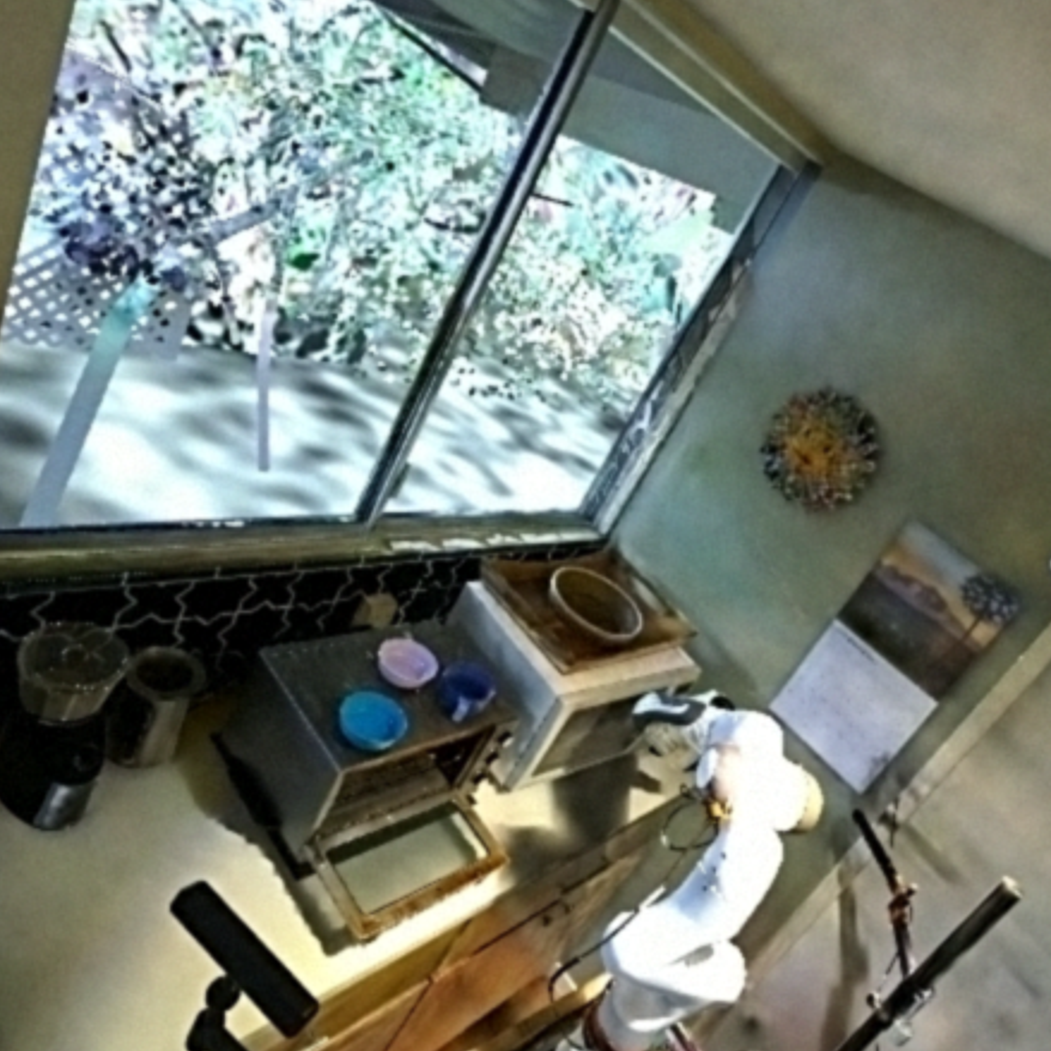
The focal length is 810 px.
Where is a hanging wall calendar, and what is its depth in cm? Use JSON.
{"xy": [879, 666], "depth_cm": 193.6}
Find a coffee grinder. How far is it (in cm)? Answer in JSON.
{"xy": [61, 659], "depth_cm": 122.7}
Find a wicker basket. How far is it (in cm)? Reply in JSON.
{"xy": [592, 614], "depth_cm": 202.5}
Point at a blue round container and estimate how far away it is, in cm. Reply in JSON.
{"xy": [465, 683], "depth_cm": 163.0}
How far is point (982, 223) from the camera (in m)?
1.781
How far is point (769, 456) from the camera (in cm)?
206.8
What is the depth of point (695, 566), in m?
2.243
